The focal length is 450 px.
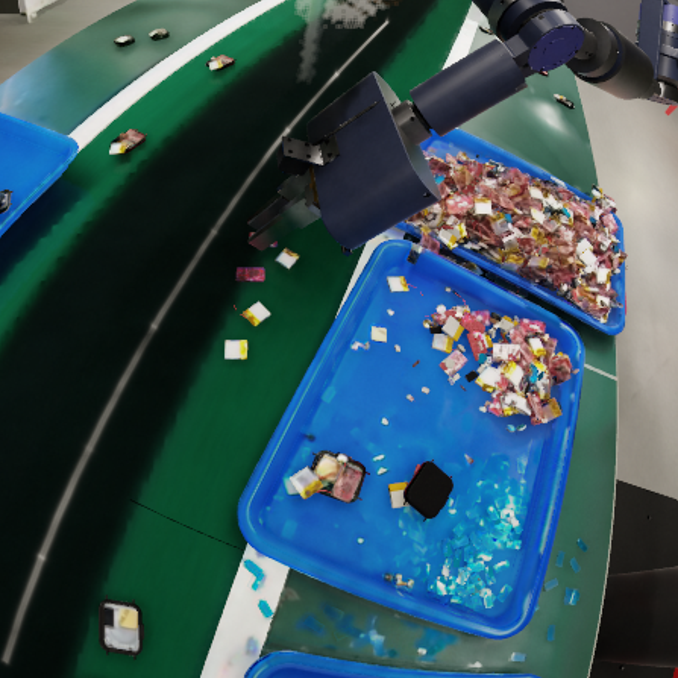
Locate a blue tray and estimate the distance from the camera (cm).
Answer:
(342, 405), 38.0 cm

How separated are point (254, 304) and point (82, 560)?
0.28 meters

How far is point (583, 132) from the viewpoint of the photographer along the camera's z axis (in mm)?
756

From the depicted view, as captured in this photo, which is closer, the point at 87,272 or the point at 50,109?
the point at 87,272

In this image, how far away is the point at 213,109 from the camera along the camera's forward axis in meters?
0.57

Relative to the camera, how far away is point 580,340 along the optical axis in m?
0.44

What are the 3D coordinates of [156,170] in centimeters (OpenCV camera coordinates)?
(-22.6, -20.4, 49.3)

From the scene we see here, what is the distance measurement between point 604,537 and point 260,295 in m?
0.43

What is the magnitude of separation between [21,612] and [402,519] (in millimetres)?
332

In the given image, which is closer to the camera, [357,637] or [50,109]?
[357,637]

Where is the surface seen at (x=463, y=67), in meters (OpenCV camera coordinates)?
(0.090, -0.204, 0.284)

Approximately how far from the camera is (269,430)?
14.55 inches

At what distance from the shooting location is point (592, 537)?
36.3 cm

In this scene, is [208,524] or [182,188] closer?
[208,524]

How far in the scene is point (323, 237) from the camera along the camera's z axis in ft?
1.58

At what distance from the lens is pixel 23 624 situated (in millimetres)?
248

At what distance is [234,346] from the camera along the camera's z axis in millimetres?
396

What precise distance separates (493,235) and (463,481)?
0.829ft
